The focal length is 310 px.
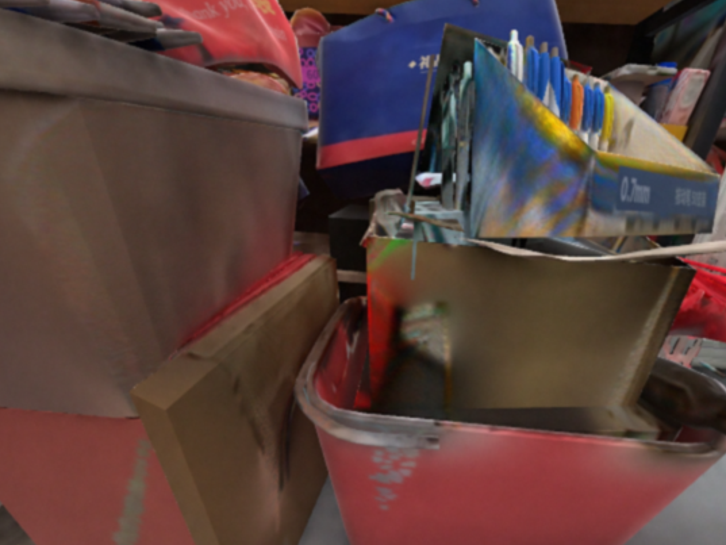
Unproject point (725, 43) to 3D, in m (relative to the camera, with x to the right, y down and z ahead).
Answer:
(0.542, -0.338, 0.385)

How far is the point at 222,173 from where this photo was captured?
10.46 inches

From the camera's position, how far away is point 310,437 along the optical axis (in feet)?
1.319

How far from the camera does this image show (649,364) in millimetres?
239

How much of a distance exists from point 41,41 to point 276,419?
11.72 inches

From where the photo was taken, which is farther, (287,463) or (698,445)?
(287,463)

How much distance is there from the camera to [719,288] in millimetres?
371

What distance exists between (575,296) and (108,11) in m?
0.326

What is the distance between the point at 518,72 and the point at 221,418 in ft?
1.080

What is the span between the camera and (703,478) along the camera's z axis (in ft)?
1.254

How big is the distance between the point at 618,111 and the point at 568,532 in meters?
0.438

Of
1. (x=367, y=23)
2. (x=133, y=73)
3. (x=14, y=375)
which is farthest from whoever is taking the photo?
(x=367, y=23)

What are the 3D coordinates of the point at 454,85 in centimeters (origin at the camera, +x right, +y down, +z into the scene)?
(7.9, -14.6, 24.4)

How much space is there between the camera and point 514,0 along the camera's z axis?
35.7cm

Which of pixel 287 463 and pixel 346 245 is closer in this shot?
pixel 287 463

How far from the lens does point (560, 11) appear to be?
0.606 m

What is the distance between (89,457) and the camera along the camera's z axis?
29.0 centimetres
